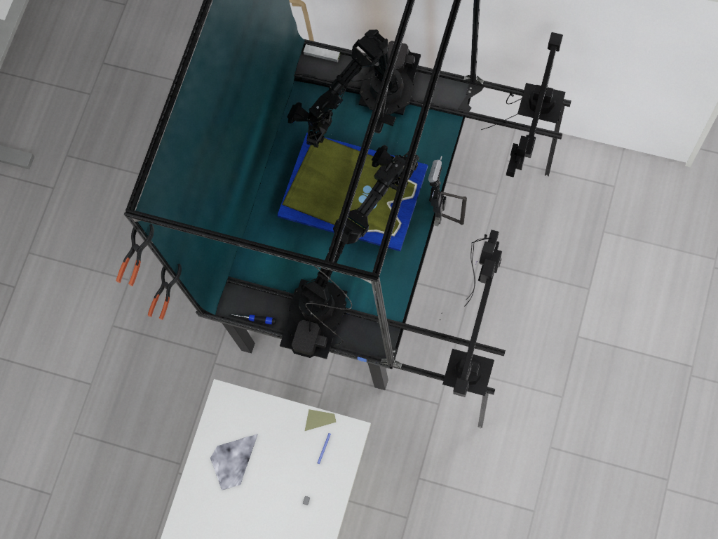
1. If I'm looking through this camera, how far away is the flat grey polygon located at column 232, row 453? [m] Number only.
4.27
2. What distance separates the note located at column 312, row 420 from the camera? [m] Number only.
4.29
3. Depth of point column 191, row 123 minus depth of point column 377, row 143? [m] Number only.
-0.89
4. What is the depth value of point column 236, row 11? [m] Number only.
3.85
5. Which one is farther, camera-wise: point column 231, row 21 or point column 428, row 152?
point column 428, row 152
